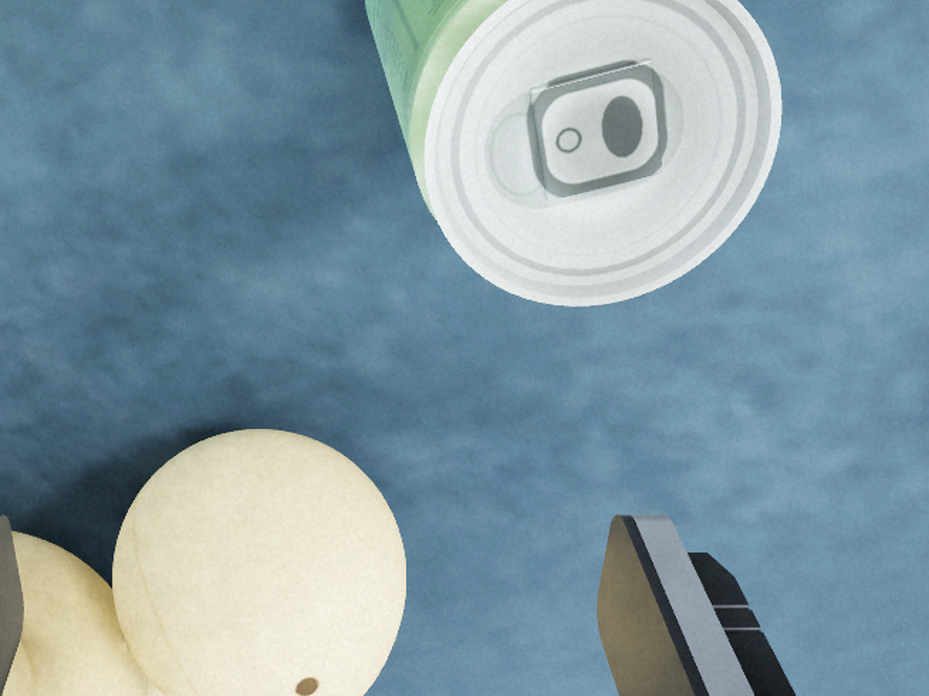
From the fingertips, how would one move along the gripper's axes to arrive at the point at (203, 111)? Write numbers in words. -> Left three centimetres, up one centimetre, forward seventeen centimetres.
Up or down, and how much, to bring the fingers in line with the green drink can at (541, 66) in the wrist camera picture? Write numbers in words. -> Up six centimetres.
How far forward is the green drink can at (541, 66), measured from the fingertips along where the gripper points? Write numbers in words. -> Three centimetres.
